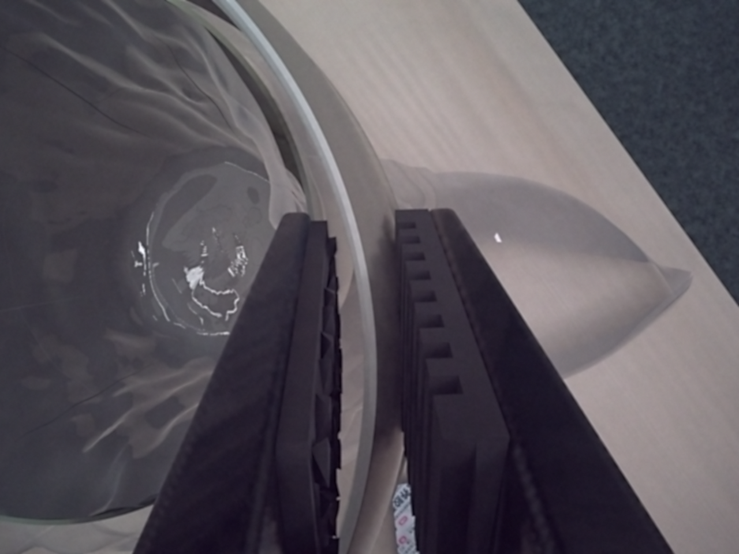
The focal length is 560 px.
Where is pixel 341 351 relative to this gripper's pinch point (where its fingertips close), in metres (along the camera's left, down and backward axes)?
(0.004, 0.007, -0.001)

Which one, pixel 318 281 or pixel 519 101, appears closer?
pixel 318 281

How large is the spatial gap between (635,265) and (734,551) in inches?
5.28

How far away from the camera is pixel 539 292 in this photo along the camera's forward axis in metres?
0.250

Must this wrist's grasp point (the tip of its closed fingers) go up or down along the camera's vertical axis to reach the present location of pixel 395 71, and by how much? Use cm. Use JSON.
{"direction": "up", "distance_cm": 9.5}

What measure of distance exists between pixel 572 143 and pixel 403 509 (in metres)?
0.179

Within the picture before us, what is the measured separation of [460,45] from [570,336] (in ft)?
0.453

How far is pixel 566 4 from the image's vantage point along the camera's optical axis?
2.786 ft

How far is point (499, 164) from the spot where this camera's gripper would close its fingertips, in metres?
0.193

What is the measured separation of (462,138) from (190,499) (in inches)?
9.35

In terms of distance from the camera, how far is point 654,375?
24.7cm

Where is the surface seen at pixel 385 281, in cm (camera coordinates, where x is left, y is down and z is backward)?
(-0.2, 0.1, -6.2)

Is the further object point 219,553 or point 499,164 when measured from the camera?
point 499,164

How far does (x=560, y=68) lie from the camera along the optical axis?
244 mm

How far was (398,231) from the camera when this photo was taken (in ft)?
0.203

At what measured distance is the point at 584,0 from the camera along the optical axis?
0.847m

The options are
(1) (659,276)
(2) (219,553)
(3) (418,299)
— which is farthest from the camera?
(1) (659,276)

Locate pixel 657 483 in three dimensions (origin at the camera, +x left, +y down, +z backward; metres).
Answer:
(-0.128, 0.092, -0.249)

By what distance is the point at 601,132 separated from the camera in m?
0.244

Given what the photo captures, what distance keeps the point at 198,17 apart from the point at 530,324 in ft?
0.608

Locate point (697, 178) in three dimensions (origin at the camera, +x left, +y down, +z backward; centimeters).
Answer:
(-49.5, -14.9, -84.4)

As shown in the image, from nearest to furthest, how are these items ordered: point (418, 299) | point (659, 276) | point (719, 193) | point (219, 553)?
point (219, 553) → point (418, 299) → point (659, 276) → point (719, 193)

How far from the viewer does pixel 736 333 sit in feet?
0.797

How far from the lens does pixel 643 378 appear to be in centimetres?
24.7

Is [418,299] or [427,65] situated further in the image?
[427,65]

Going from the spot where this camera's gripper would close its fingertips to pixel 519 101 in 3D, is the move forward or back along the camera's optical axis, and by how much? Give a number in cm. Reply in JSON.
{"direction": "forward", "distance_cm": 17.4}

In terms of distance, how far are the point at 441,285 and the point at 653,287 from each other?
0.749 ft
